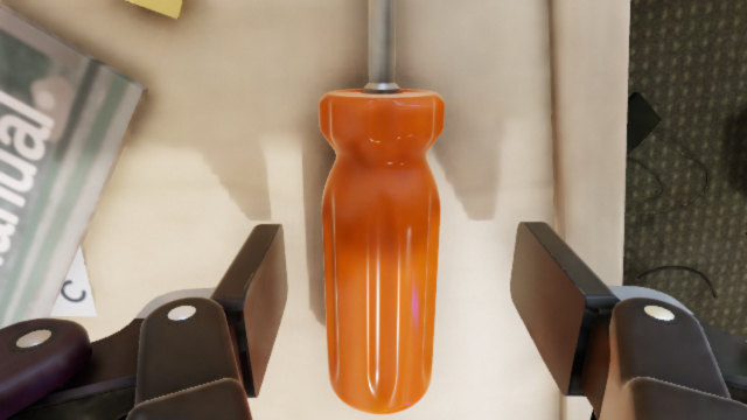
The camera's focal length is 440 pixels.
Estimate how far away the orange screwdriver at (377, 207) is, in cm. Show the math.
Physical size ~ 2.9 cm
Endpoints: (322, 207), (440, 207)
Size in the image = 440 - 322 = 118 px
Distance = focal length * physical size / size in the image = 440 * 2.9 / 118 = 10.8 cm
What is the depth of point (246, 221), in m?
0.129
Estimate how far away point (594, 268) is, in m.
0.131
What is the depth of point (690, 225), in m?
0.888
